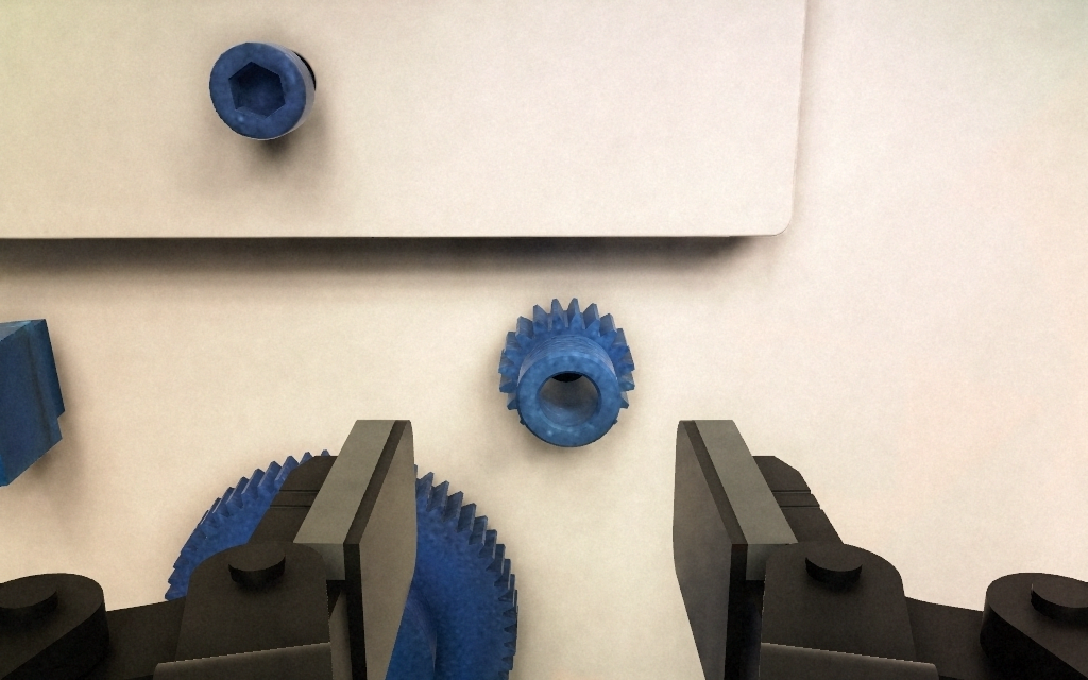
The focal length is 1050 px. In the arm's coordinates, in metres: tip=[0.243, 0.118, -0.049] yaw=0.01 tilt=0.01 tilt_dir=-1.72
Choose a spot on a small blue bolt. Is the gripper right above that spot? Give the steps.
Small blue bolt: at (277, 81)
Where the gripper would land: (545, 424)
Gap right in the picture ~ -0.036 m
Gap up in the picture ~ 0.052 m
Picture right, in the arm's axes = (cos(yaw), sin(yaw)) = (cos(0.01), sin(0.01)) = (1.000, 0.010)
Picture up, in the arm's axes = (-sin(yaw), cos(yaw)) = (-0.010, 1.000)
Move = gap right * picture right + gap up * picture up = -0.036 * (1.000, 0.010) + 0.052 * (-0.010, 1.000) = (-0.037, 0.052) m
New position = tip + move = (0.243, 0.118) + (-0.037, 0.052) = (0.206, 0.170) m
Distance to move = sqrt((-0.037)**2 + 0.052**2) = 0.064 m
Lined up (within 0.02 m)? 0.064 >= 0.02, so no
